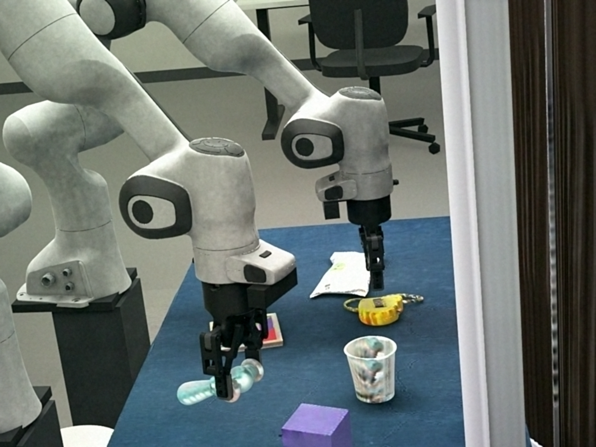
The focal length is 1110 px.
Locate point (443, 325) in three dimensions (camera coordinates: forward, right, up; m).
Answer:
(1.901, 0.249, -0.176)

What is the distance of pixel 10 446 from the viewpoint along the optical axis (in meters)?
1.642

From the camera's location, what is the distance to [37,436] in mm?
1715

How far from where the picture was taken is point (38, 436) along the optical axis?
67.65 inches

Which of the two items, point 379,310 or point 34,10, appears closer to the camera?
point 34,10

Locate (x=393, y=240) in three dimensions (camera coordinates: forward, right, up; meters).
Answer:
(2.307, 0.199, -0.034)

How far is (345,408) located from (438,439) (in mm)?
168

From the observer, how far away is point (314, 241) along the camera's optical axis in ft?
7.684

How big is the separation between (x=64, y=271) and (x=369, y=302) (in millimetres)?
596

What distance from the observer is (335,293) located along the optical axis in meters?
2.077

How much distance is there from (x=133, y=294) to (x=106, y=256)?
0.379ft

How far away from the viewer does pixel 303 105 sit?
6.253 feet

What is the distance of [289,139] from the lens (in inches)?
71.77

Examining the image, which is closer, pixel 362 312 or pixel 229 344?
pixel 229 344

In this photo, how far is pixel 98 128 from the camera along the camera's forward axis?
2.065 meters

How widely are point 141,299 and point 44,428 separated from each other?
545 millimetres

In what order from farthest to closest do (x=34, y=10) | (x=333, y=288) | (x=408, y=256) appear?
(x=408, y=256), (x=333, y=288), (x=34, y=10)
